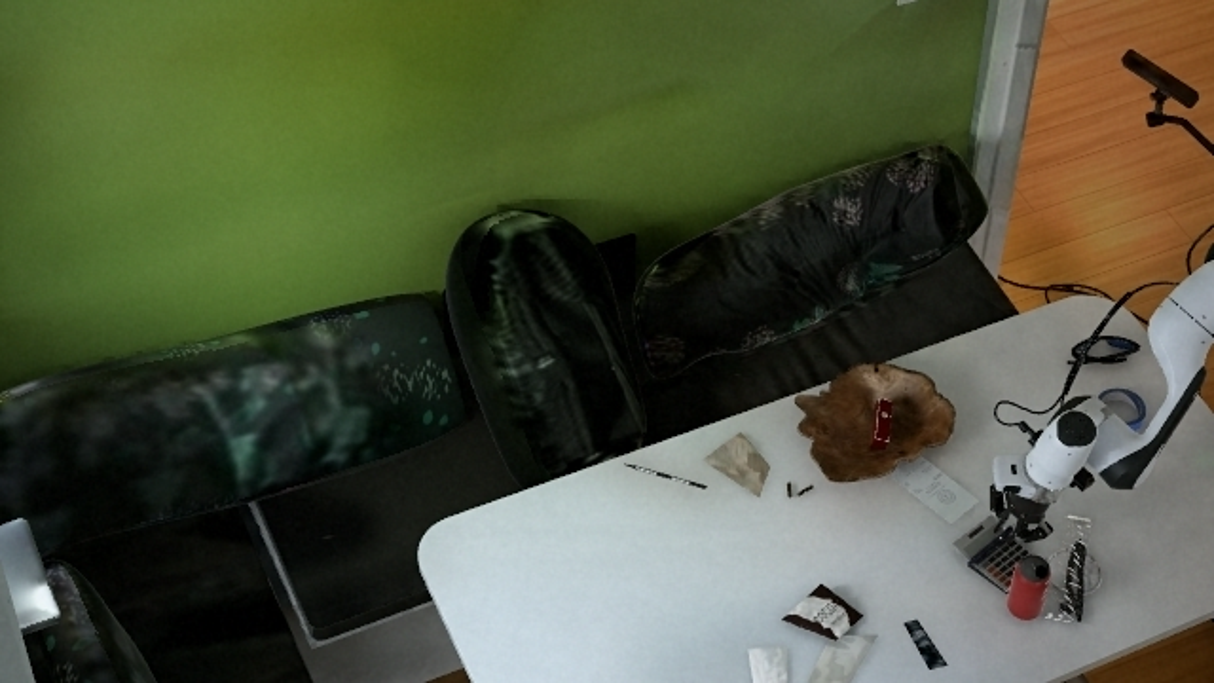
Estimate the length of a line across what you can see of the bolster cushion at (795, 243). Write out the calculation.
Real span ≈ 27.2 cm
Edge pixels: (773, 197), (830, 313)
Span in pixels = √((830 - 773)² + (313 - 197)²) = 129 px
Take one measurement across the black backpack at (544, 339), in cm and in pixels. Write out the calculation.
Real span ≈ 32.1 cm
Edge pixels: (464, 366), (620, 314)
Span in pixels = √((620 - 464)² + (366 - 314)²) = 164 px
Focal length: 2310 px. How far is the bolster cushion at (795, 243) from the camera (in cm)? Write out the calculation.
Depth = focal length · real span / span in pixels = 2310 · 27.2 / 129 = 487.1 cm
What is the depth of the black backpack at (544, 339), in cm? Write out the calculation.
Depth = focal length · real span / span in pixels = 2310 · 32.1 / 164 = 452.1 cm
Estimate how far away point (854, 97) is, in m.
4.806
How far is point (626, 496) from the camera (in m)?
4.307
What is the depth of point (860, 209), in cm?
485.7
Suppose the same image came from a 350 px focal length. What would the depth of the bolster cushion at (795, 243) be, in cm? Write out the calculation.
Depth = focal length · real span / span in pixels = 350 · 27.2 / 129 = 73.8 cm
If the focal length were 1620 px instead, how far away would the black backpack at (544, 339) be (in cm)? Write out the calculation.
Depth = focal length · real span / span in pixels = 1620 · 32.1 / 164 = 317.1 cm
